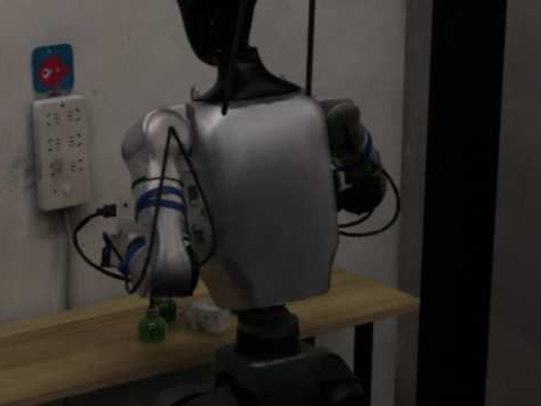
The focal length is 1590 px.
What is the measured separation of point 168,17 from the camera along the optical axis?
262.8cm

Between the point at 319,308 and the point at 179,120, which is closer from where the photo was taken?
the point at 179,120

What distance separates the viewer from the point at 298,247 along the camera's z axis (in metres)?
2.158

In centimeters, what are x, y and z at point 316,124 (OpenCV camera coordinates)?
(6.3, -10.7, 217.8)

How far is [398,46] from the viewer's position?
294.7cm

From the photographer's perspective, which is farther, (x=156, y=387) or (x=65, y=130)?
(x=156, y=387)

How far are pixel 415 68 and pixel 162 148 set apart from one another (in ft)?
3.237

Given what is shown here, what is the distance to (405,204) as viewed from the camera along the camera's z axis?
119.04 inches

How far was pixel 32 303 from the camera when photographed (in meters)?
2.584

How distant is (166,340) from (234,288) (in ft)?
1.233

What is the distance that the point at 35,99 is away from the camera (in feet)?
8.231

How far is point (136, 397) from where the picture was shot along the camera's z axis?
108.33 inches

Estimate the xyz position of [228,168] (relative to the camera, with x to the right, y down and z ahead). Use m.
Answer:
(-0.056, -0.046, 2.102)

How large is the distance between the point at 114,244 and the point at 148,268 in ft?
0.661

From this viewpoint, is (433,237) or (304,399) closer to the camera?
(433,237)

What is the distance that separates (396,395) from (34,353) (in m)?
0.949

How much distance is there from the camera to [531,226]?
2.893 meters
